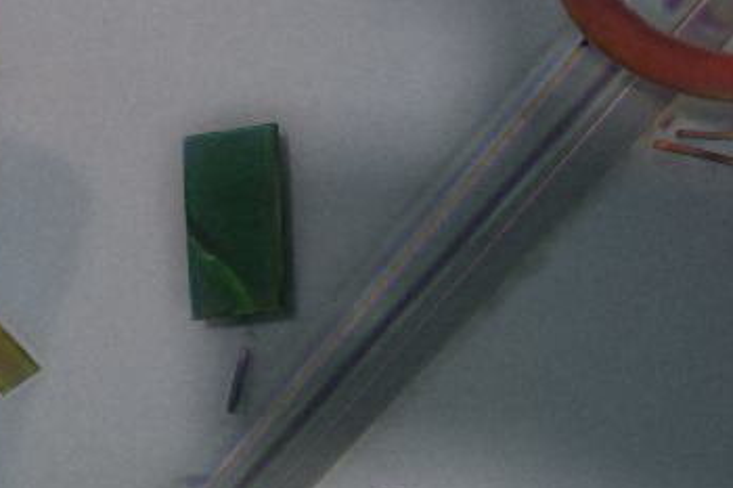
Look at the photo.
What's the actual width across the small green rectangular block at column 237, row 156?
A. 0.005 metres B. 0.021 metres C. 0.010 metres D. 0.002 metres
B. 0.021 metres
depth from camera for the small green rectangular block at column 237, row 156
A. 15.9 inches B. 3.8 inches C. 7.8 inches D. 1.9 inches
C. 7.8 inches
